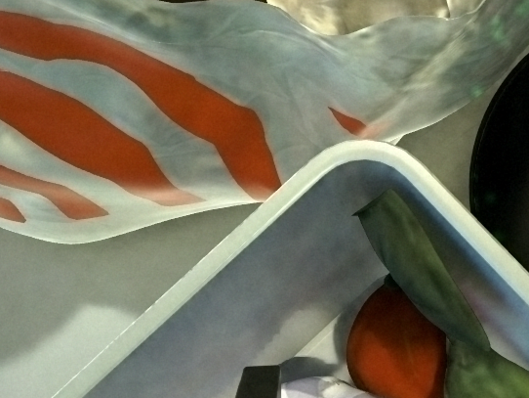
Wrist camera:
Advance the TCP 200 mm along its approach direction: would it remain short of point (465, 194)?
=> Yes
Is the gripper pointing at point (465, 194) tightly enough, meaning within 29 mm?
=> No
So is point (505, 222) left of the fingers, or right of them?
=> Right
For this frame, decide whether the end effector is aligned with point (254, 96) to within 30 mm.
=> No
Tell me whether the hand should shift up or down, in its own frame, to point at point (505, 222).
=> Down
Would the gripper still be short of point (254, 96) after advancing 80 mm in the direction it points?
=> Yes
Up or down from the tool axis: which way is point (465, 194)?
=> Down
